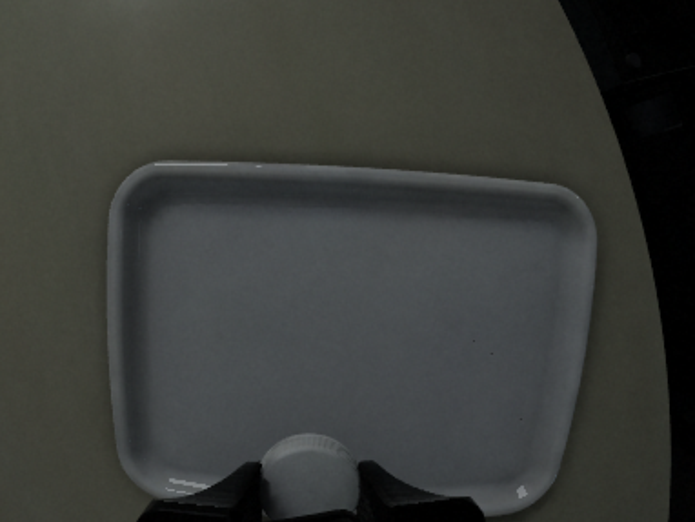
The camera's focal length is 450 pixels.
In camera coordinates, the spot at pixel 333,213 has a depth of 22.1cm.
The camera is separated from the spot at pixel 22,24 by 20.4cm.
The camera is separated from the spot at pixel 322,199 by 21.9cm.
